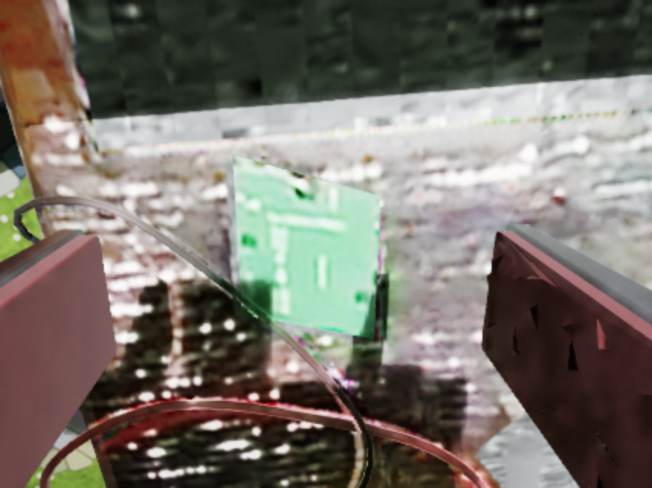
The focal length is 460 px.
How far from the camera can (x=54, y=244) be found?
0.064 metres

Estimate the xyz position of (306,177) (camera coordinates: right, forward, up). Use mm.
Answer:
(-6, 129, 19)

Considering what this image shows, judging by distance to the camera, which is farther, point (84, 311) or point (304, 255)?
point (304, 255)

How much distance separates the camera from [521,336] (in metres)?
0.066

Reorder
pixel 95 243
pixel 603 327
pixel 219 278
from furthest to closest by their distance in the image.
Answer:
pixel 219 278
pixel 95 243
pixel 603 327

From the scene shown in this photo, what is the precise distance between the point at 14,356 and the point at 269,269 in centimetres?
9.0

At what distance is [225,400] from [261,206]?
0.072 metres

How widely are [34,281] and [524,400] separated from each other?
0.065 meters

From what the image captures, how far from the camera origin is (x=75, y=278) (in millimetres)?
63

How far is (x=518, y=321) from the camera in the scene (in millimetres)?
67

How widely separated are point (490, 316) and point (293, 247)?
7.1cm

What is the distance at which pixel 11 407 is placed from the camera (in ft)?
0.158

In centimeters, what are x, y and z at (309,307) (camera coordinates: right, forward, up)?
(-0.5, 14.2, -1.9)

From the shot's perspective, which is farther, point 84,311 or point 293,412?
point 293,412

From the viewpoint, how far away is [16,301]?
49 mm

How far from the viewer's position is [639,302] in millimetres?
48

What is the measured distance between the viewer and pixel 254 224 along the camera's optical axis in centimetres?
13.3
